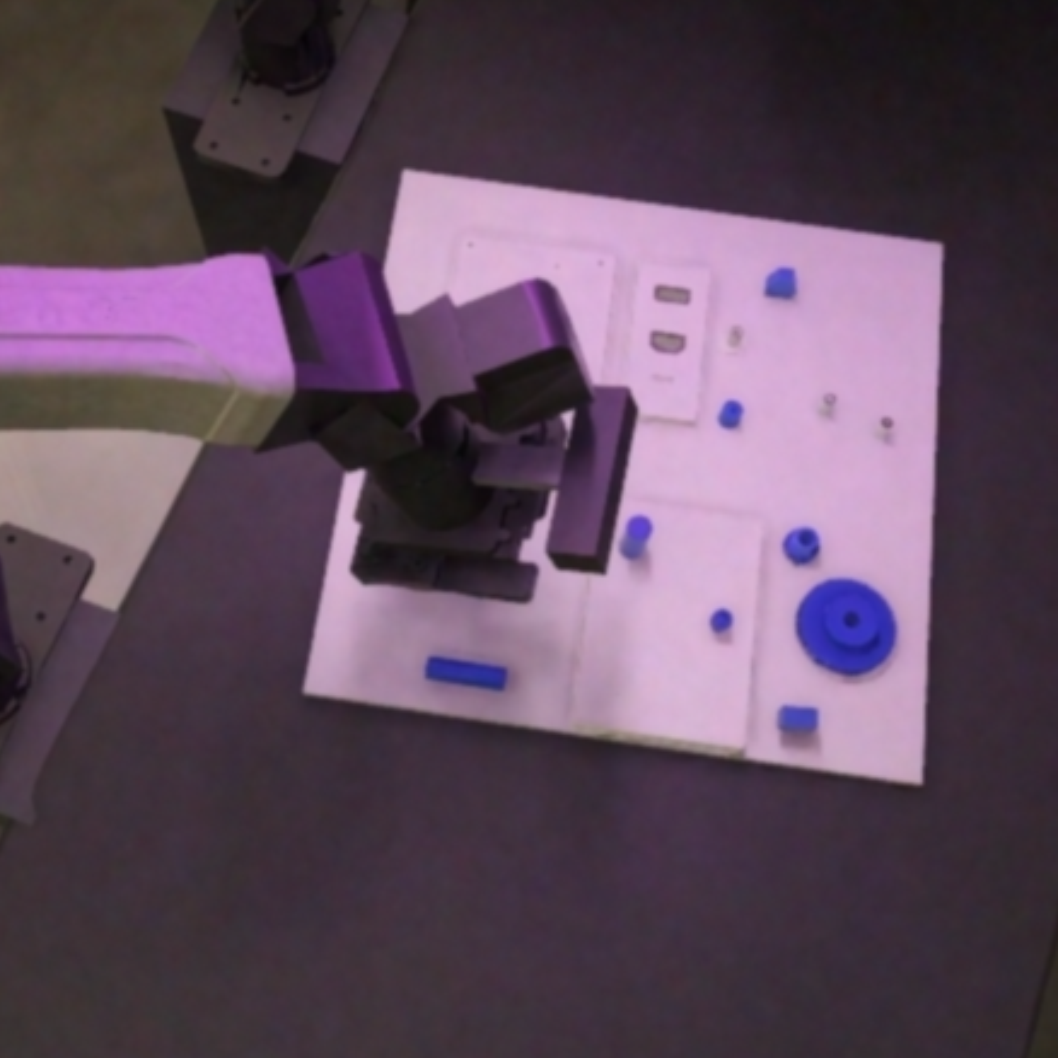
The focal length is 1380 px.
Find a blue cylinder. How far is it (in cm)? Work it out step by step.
Position in the image: (484, 679)
Edges: (425, 667), (507, 680)
Apparent size = sqrt((507 - 425)^2 + (680 - 667)^2) = 83 px
True size ≈ 5.1 cm
Distance from the camera = focal length * true size / apparent size = 1380 * 5.1 / 83 = 84.8 cm
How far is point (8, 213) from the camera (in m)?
1.824
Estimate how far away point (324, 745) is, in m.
0.849
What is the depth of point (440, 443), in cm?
64.8
